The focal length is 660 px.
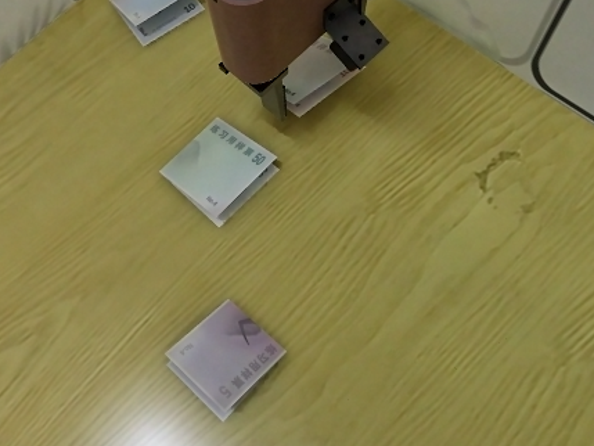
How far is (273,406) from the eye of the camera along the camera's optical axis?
0.472 metres

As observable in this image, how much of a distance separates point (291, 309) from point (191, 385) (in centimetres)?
9.1

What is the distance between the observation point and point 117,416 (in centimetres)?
47.1

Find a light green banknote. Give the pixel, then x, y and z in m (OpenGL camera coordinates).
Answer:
[197,171], at (-0.080, 0.042, -0.526)

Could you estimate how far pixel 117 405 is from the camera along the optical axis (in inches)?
18.65

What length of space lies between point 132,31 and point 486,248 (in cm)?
35.3

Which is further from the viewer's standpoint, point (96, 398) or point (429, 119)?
point (429, 119)

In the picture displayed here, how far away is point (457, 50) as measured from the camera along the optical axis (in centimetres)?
56.9

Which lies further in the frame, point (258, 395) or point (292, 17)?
point (258, 395)

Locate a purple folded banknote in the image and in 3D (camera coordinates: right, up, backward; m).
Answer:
(223,352), at (-0.052, -0.091, -0.469)

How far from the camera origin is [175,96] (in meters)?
0.562

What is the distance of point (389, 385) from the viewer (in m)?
0.476

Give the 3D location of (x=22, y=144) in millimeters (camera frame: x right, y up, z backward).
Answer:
(-237, 68, -550)

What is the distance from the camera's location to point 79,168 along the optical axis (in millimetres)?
541

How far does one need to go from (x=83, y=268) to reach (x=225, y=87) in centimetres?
19.3

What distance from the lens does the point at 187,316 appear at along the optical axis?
1.625 feet

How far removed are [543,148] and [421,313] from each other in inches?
6.41

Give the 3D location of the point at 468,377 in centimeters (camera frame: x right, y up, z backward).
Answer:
(11.6, -10.6, -47.7)

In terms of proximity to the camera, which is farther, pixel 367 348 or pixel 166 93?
pixel 166 93
